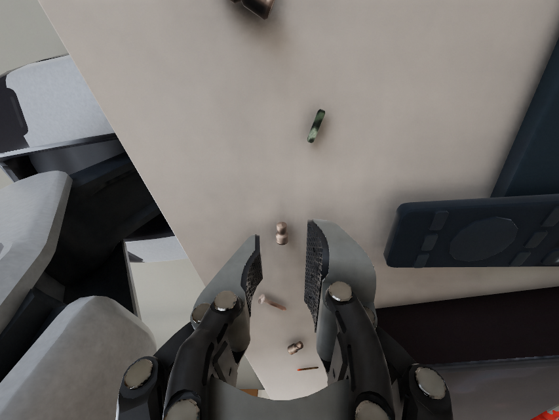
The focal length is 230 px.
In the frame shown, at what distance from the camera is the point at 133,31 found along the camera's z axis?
0.09 metres

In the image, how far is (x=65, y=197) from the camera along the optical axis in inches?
15.45

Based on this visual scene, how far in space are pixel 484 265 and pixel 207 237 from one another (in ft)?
0.53

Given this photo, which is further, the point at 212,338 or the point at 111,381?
the point at 111,381

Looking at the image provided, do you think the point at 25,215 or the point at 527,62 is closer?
the point at 527,62

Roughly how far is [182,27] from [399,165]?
0.365 feet

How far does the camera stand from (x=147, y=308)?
163.9cm

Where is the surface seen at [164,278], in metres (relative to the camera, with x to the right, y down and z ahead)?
(-0.729, 0.436, 1.420)

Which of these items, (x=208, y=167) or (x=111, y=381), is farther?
(x=111, y=381)

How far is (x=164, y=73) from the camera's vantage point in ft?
0.31

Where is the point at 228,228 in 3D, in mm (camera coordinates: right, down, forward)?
(-32, 12, 143)

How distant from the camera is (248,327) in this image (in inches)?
3.68

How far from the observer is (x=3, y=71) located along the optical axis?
0.76m

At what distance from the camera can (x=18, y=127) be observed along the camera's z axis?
0.50 m

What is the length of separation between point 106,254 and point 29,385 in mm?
437

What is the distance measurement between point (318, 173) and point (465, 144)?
2.74 inches

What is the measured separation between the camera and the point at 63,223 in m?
0.45
